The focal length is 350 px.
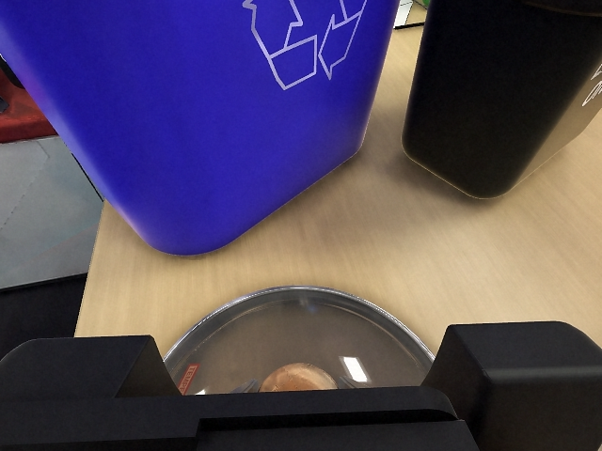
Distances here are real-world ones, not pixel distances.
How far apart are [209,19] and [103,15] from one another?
4.0cm

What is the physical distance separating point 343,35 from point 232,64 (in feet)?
0.284

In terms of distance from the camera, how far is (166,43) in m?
0.137

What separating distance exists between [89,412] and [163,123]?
0.146m

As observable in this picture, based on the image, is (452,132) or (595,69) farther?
(452,132)

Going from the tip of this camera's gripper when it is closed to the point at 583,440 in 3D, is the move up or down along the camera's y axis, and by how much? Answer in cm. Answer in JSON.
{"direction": "up", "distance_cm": 4.0}

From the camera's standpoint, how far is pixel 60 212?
886mm

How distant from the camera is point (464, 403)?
0.049m

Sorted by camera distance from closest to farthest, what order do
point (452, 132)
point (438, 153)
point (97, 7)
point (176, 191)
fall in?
point (97, 7)
point (176, 191)
point (452, 132)
point (438, 153)

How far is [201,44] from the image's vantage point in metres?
0.147

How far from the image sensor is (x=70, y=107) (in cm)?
15.4

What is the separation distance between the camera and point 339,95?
0.248m

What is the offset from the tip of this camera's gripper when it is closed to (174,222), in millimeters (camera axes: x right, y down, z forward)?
(-78, -73, 65)

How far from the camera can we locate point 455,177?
282 millimetres

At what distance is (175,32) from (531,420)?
15.8 centimetres

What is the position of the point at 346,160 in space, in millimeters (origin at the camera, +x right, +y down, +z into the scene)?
(42, -61, 322)

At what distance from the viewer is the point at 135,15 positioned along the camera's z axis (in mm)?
125

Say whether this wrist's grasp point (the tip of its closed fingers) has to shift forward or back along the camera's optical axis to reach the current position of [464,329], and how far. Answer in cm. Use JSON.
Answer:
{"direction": "back", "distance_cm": 10.2}

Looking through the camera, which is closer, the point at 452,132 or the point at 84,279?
the point at 452,132

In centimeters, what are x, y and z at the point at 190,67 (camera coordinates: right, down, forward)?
(-4.8, -6.8, 14.9)

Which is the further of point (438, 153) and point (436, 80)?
point (438, 153)

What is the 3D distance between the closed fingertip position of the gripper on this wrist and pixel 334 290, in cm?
7.9

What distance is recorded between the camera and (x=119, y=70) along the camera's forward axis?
137 millimetres

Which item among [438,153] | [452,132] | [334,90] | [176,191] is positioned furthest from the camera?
[438,153]

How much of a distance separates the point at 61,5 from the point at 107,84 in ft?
0.095

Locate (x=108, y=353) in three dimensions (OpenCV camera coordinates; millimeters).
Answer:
(-26, 17, 47)

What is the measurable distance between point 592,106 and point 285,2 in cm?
25.6
